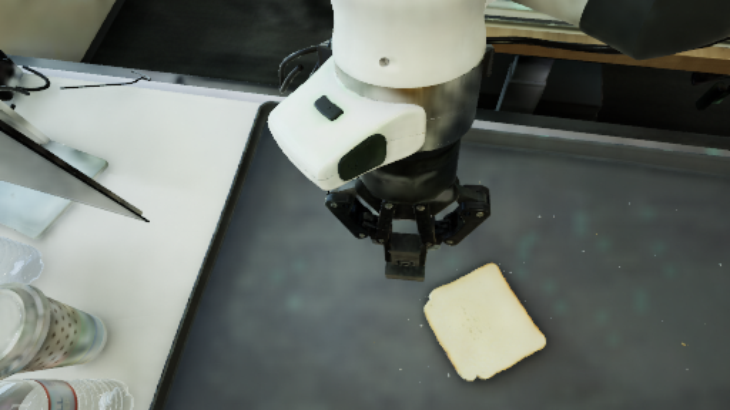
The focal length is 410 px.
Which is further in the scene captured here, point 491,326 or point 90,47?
point 90,47

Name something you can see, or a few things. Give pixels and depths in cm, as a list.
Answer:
- black block (405, 266): 42.6 cm
- bread slice (456, 308): 45.4 cm
- paper cup (77, 329): 44.2 cm

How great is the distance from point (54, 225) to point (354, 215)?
46.9 cm

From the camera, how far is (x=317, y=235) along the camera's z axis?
1.693ft

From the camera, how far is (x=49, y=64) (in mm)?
932

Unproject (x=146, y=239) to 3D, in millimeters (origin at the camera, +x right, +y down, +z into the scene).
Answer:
(-292, 47, 541)

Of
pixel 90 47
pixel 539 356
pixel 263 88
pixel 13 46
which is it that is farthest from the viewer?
pixel 90 47

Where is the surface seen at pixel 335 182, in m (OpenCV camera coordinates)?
(-0.016, -0.012, 0.223)

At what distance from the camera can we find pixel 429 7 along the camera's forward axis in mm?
177

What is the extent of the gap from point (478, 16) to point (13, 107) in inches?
29.88

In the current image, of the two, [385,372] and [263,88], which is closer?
[385,372]

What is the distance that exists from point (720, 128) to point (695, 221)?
1172mm

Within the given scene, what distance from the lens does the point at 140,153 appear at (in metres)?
0.60

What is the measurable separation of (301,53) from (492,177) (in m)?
0.30

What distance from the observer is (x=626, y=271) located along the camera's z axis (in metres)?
0.46

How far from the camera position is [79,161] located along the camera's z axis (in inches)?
23.35

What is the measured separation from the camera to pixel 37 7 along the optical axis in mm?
1520

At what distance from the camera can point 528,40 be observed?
313 millimetres
